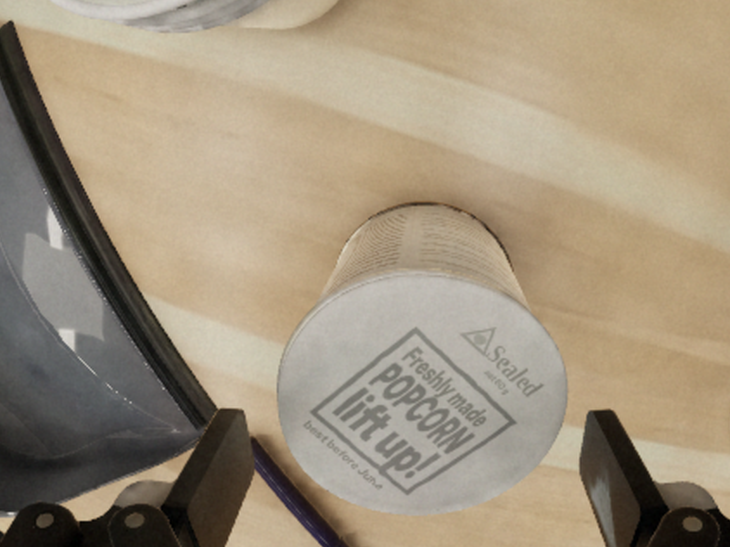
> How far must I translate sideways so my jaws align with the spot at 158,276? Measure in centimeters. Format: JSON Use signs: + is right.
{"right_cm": -11.9}
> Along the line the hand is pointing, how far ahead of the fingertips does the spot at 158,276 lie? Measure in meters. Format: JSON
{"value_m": 0.086}
